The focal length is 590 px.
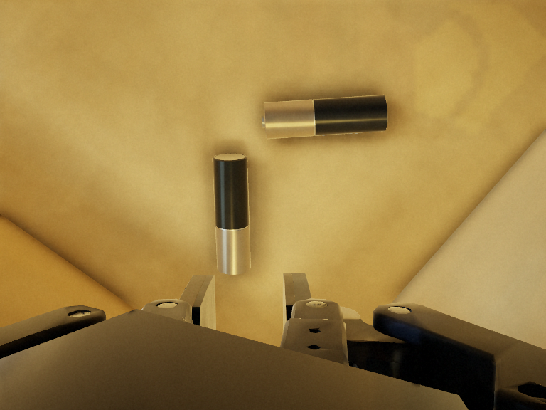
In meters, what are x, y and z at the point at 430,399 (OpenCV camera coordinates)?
(0.014, 0.017, 0.052)

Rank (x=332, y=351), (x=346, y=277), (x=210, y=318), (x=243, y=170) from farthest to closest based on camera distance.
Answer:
1. (x=346, y=277)
2. (x=243, y=170)
3. (x=210, y=318)
4. (x=332, y=351)

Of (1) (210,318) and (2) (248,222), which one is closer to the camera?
(1) (210,318)

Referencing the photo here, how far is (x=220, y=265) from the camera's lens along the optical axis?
24.9 cm

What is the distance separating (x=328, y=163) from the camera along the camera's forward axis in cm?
25.2

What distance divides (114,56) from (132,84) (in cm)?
1.3

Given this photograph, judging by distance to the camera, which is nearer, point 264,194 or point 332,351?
point 332,351

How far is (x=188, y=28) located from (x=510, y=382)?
0.189 metres

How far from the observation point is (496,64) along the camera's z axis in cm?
24.4

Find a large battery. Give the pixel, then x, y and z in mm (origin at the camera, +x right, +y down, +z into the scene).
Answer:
(227,227), at (-19, 9, 243)

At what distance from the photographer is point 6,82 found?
243mm

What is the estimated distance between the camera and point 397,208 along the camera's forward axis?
25.7 centimetres

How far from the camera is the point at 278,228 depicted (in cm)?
25.8

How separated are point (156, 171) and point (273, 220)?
5.4cm

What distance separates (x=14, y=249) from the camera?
0.239 m

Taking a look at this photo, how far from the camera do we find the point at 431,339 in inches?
4.78

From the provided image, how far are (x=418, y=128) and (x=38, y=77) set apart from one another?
158mm

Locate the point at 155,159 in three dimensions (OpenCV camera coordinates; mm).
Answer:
(-50, -19, 251)
